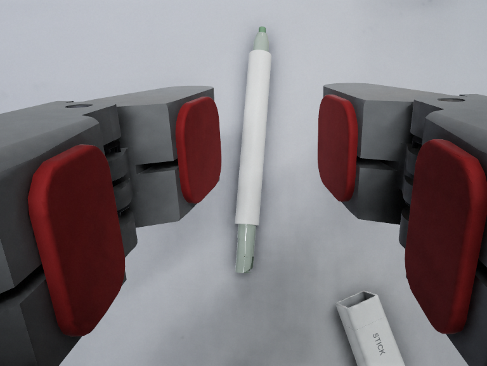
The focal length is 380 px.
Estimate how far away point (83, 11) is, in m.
0.20
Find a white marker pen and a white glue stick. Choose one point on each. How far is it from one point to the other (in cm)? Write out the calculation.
White marker pen: pixel (247, 236), depth ≈ 19.3 cm
White glue stick: pixel (357, 307), depth ≈ 19.1 cm
Offset across the image ≈ 6.6 cm
Depth offset = 19.3 - 19.1 = 0.2 cm
Straight-line distance = √(offset across the image² + depth offset²) = √(6.6² + 0.2²) = 6.6 cm
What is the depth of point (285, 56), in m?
0.22
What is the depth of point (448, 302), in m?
0.06
